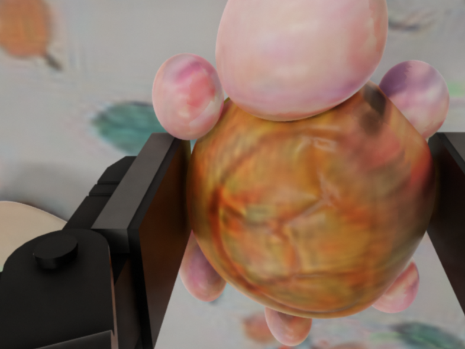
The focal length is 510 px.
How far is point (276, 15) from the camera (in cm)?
7.3
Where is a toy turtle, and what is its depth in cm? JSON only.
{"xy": [324, 196], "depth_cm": 8.3}
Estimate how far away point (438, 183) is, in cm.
9.9
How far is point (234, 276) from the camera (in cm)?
9.8
